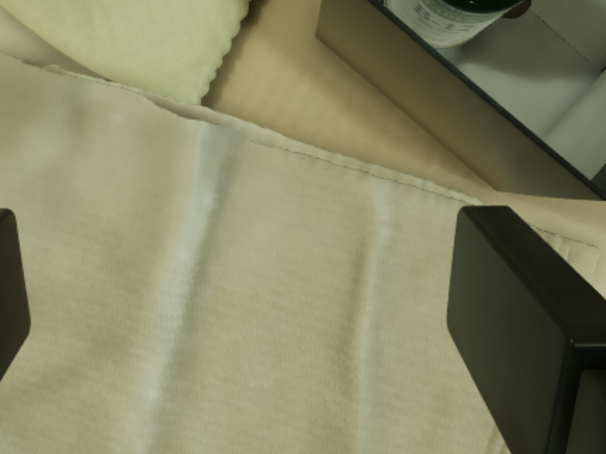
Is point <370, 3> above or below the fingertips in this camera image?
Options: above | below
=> above
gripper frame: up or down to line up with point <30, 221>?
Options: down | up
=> down
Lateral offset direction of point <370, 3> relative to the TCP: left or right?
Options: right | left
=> right
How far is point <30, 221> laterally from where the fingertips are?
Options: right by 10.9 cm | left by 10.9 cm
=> left by 10.9 cm
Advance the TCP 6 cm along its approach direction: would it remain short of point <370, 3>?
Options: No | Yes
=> Yes
